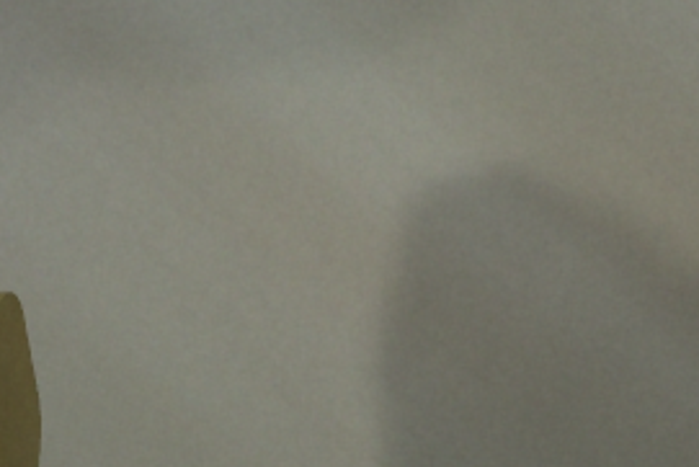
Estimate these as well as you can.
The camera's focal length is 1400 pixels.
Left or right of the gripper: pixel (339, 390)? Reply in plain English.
Pretty sure it's left.
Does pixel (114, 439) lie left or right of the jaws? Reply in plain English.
Left, I think.
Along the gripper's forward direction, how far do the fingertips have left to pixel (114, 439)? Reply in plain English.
0.094 meters more.
